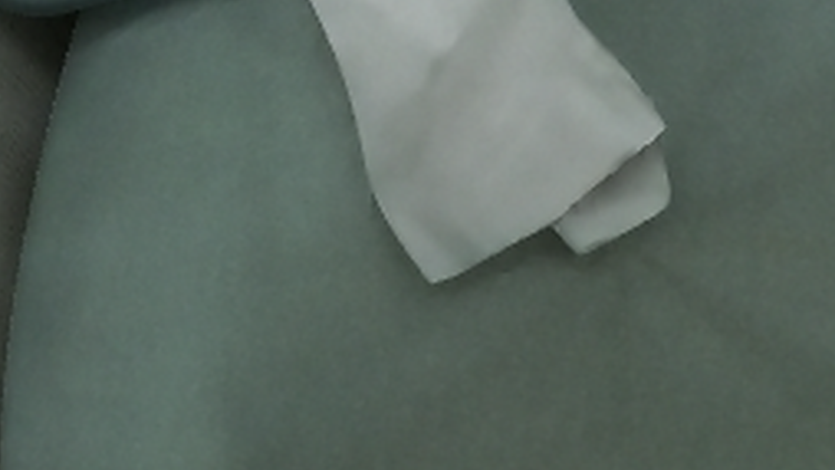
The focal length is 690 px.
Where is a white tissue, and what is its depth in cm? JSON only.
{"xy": [442, 116], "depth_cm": 26.6}
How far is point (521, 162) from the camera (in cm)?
24.4
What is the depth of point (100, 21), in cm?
38.2
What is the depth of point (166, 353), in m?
0.280
